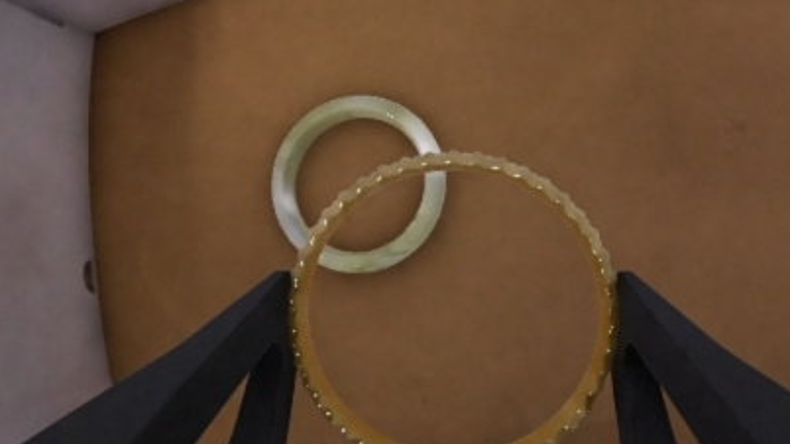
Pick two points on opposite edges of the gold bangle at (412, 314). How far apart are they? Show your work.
Physical size ≈ 6.7 cm
Endpoints: (288, 314), (618, 314)
Size in the image = 618 - 288 = 330 px
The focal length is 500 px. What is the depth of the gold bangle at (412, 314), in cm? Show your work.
Depth = focal length · physical size / size in the image = 500 · 6.7 / 330 = 10.2 cm
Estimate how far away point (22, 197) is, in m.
0.177
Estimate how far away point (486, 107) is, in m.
0.228
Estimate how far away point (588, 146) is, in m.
0.227
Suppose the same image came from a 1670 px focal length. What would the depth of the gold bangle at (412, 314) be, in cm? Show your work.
Depth = focal length · physical size / size in the image = 1670 · 6.7 / 330 = 33.9 cm
